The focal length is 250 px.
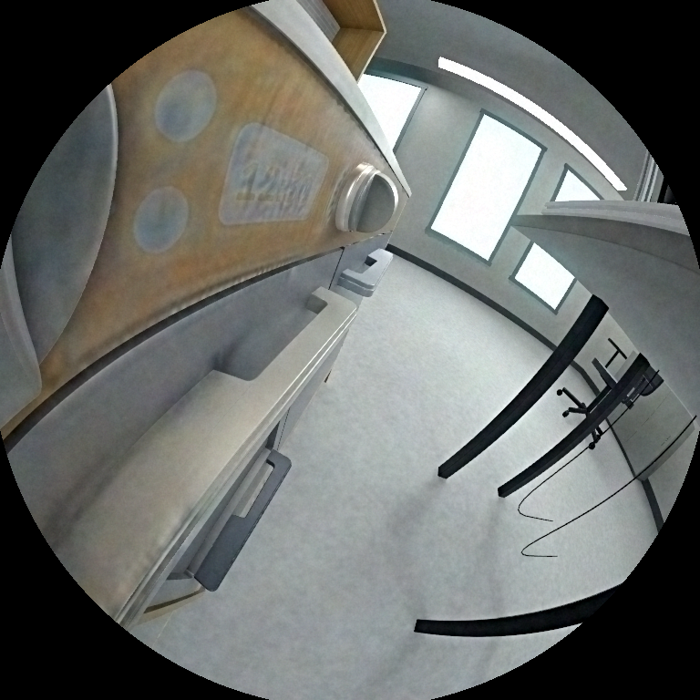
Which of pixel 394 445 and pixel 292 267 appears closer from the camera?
pixel 292 267

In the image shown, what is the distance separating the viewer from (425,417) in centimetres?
83.2

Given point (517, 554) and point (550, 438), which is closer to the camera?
point (517, 554)

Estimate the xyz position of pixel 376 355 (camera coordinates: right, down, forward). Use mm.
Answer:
(113, 21, 1033)

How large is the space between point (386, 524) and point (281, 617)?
0.328 meters

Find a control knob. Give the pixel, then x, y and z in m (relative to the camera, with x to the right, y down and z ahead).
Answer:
[375,211], at (0.018, -0.096, 0.152)

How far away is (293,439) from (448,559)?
522 millimetres

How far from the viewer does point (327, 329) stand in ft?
0.505

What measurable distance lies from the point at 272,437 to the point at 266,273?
11.57 inches

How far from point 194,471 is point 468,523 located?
2.511 feet

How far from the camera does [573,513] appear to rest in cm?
61.9

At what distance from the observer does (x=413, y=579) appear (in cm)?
37.7

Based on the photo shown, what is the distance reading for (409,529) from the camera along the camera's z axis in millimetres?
487

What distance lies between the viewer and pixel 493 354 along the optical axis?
5.291ft

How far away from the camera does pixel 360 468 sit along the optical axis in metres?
0.591

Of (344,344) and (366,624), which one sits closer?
(366,624)

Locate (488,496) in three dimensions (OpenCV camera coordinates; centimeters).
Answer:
(45.8, 48.3, 62.7)

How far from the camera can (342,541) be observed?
0.422 metres
